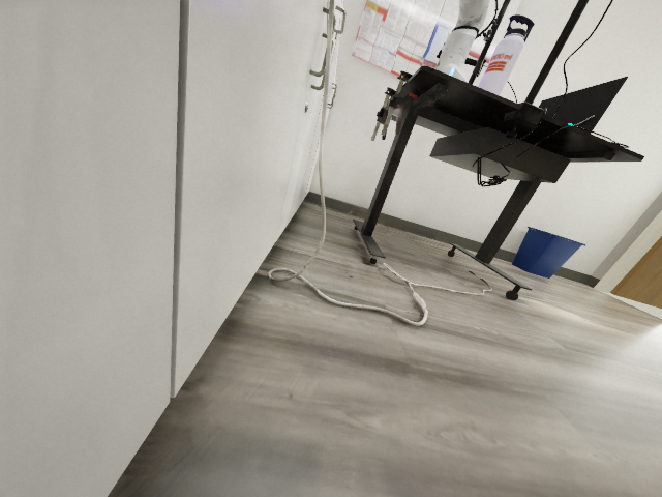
**Question:** I'm trying to figure out if the white bottle seen at (501, 63) or point (213, 141) is closer to the camera. Which?
**Answer:** point (213, 141)

**Question:** I'm trying to figure out if point (164, 484) or point (174, 243) is closer to the camera. Which?
**Answer:** point (174, 243)

**Question:** I'm trying to figure out if point (651, 433) or point (341, 177) is closer to the camera. Which?
**Answer:** point (651, 433)

